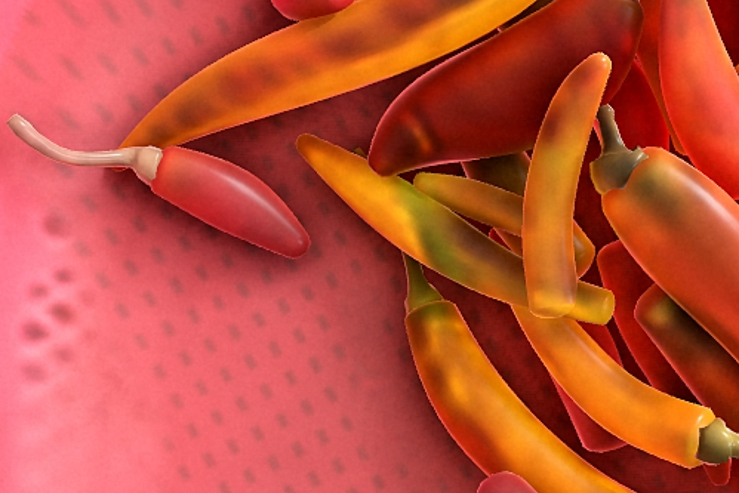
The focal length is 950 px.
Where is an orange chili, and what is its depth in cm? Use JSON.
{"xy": [390, 17], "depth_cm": 16.7}
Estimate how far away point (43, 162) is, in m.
0.178
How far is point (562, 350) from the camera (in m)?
0.172
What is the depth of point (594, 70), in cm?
15.5
